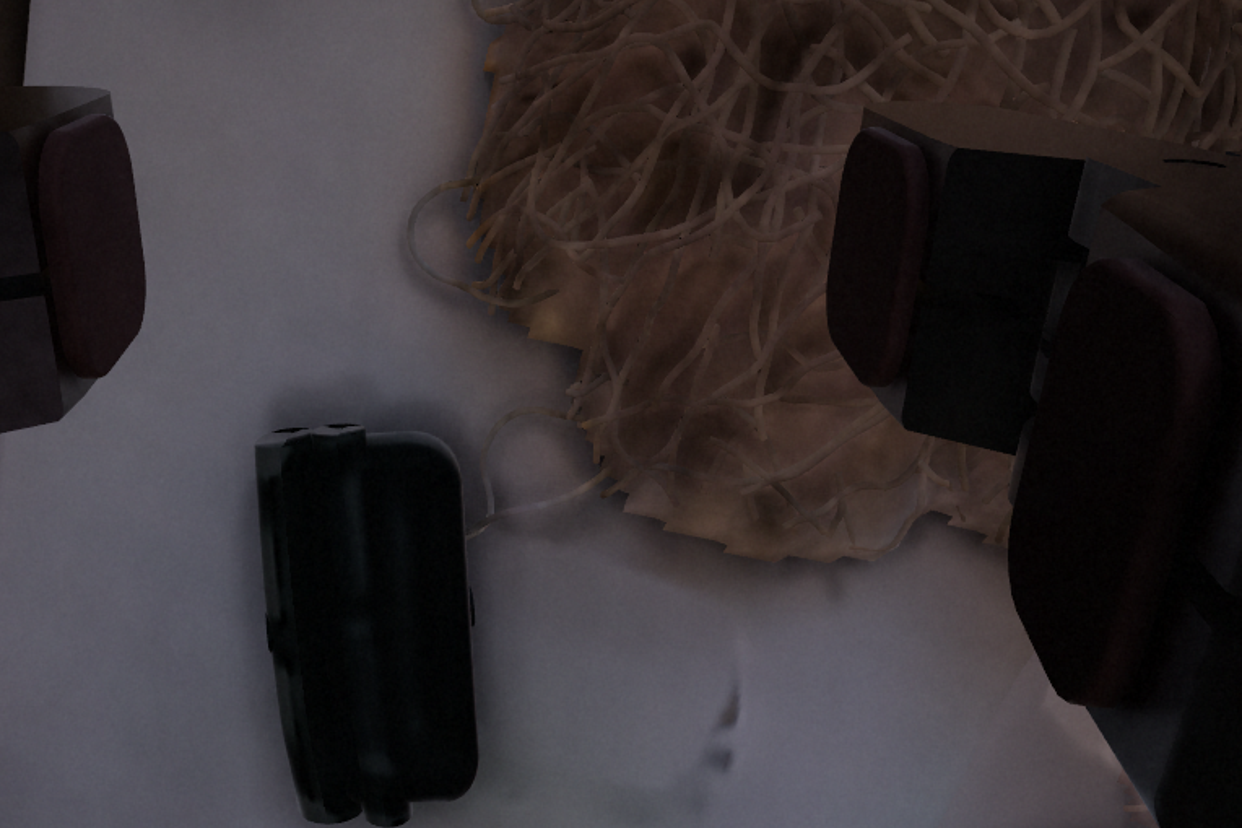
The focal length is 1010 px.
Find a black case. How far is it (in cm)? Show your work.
Location: (386, 589)
Edges: (266, 633), (474, 617)
Size in pixels = sqrt((474 - 266)^2 + (633 - 617)^2) = 209 px
Actual size ≈ 5.4 cm
Distance = focal length * actual size / size in pixels = 1010 * 5.4 / 209 = 26.1 cm
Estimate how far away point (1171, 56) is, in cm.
20.4
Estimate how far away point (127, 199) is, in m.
0.137
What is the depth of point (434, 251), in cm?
26.0
